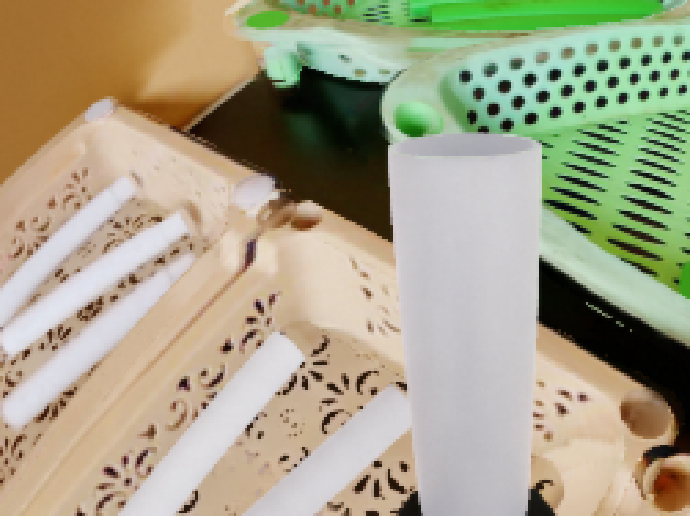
camera depth of point column 639, row 4:
37.9 centimeters
the white tube seen at column 487, row 196 distance to camera:
6.0 centimeters
nearer to lens (the green corner basket seen at column 347, row 12 / point column 325, row 240):
point column 325, row 240
point column 75, row 303 distance to camera:
29.8 centimeters
point column 394, row 363 z distance from camera:
24.0 centimeters
larger camera distance point column 438, row 388 or point column 9, row 231:
point column 9, row 231
